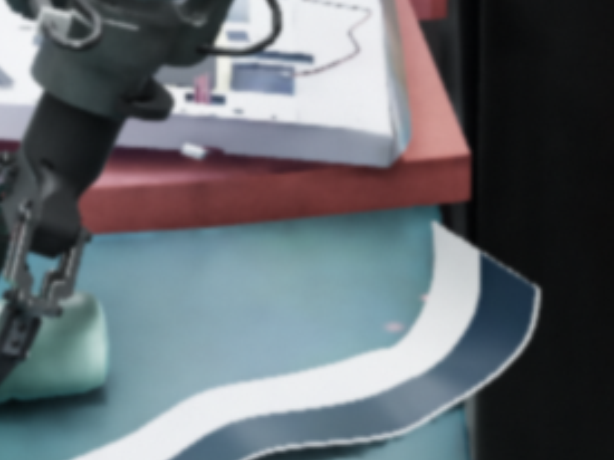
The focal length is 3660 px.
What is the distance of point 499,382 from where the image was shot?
2.839 meters

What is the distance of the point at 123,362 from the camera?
2155 mm

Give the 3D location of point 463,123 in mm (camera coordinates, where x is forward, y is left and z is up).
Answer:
(3525, -151, 102)

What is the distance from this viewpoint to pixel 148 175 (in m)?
2.303

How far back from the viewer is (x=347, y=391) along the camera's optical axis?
6.942ft

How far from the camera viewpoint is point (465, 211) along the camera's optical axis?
3574 mm

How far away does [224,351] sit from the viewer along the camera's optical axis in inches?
85.32

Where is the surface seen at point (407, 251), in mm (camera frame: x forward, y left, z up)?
(2282, -63, -13)

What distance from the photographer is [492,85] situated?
2738 mm

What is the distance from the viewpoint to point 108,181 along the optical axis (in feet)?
7.528

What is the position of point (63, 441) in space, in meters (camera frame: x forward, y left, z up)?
(2.075, 0.138, -0.119)

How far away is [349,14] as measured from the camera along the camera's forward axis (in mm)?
2465
